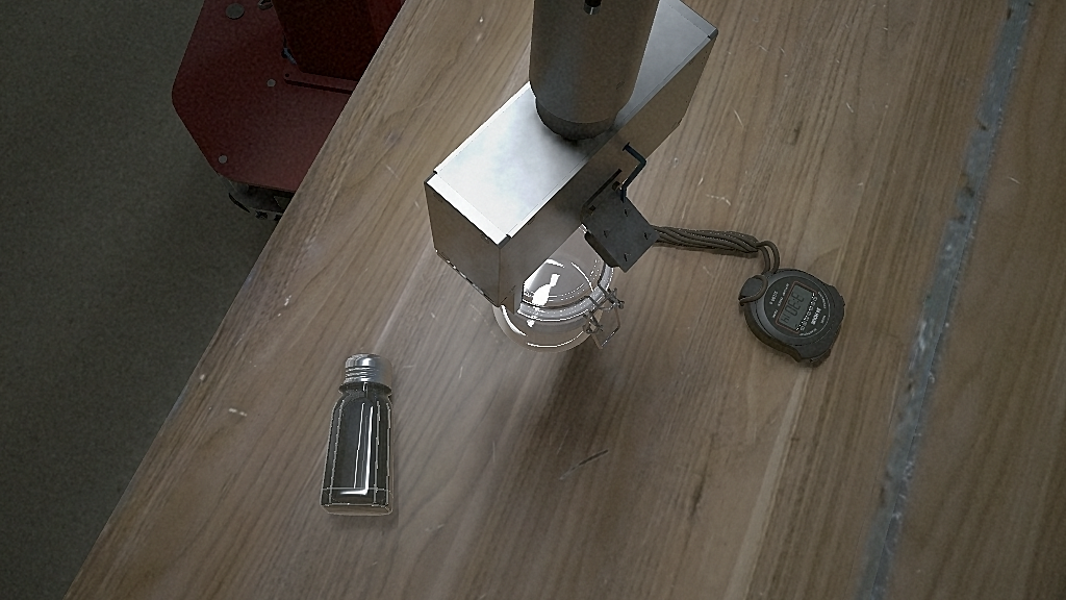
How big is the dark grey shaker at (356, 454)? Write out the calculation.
True size ≈ 8.6 cm
Edge pixels: (356, 381), (356, 515)
Size in the image = 515 - 381 = 134 px
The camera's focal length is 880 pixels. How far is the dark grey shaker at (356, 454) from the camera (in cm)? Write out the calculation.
Depth = focal length × true size / size in the image = 880 × 8.6 / 134 = 56.5 cm
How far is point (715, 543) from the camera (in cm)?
57.7
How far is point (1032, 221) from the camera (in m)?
0.66
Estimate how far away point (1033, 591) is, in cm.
56.9
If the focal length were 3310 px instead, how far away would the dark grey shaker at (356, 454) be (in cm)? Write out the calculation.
Depth = focal length × true size / size in the image = 3310 × 8.6 / 134 = 212.4 cm
